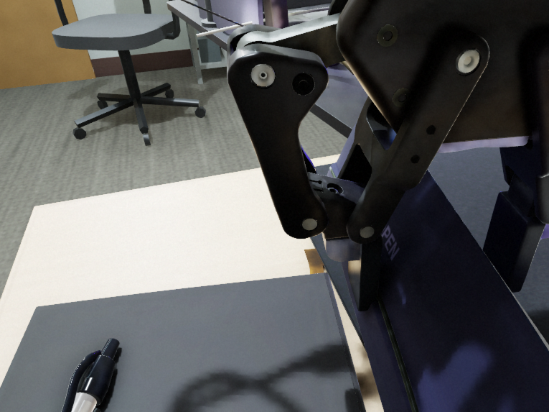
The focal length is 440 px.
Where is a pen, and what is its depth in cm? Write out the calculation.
Position in the image: (90, 380)
Endpoints: (74, 371), (110, 381)
Size in pixels = √((110 − 74)² + (381 − 371)²) = 37 px
Physical size ≈ 1.5 cm
Depth = focal length × physical size ÷ size in pixels = 440 × 1.5 ÷ 37 = 17.8 cm
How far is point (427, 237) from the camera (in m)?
0.147
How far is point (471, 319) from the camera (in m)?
0.120
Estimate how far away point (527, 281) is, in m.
0.242
